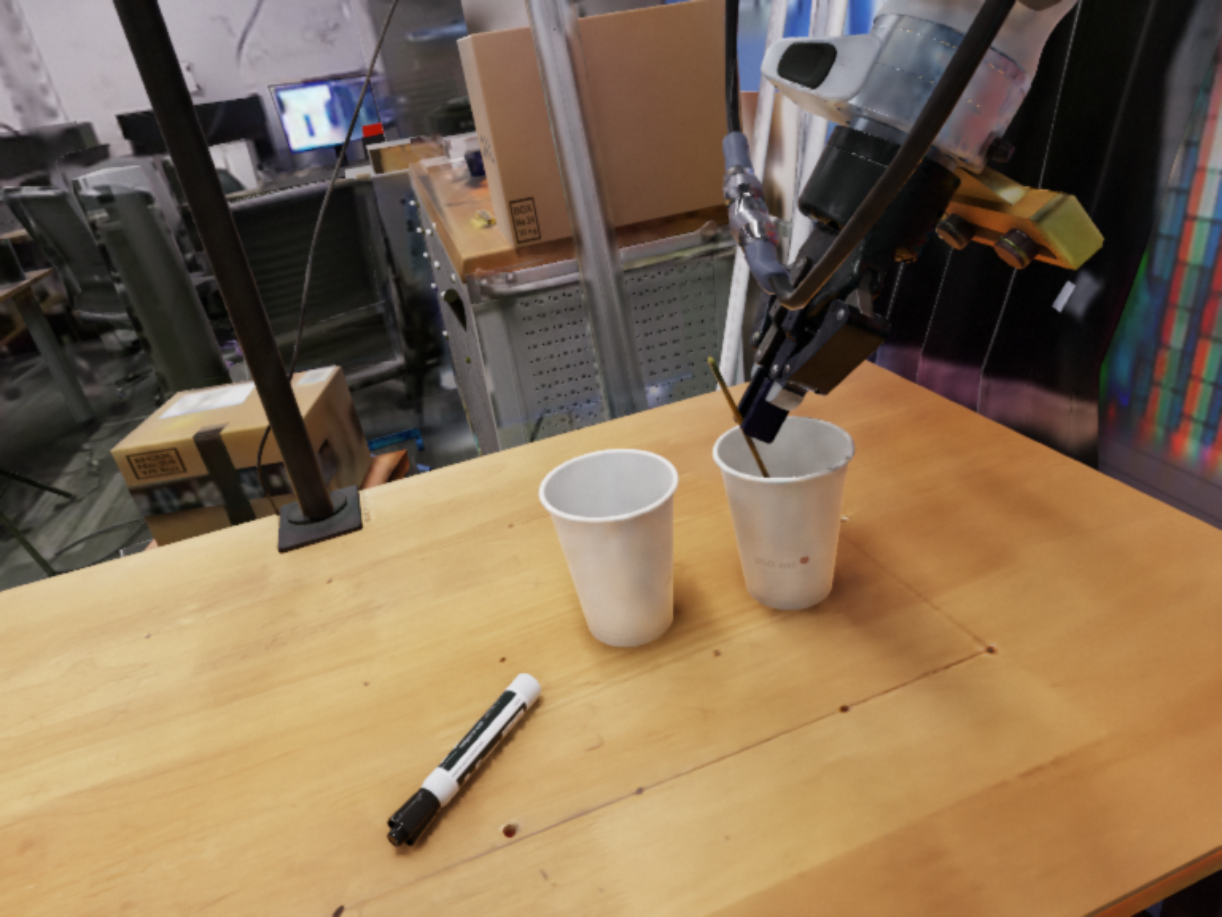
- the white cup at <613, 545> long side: 5.1 inches
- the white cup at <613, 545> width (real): 2.8 inches
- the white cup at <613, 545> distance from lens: 18.8 inches
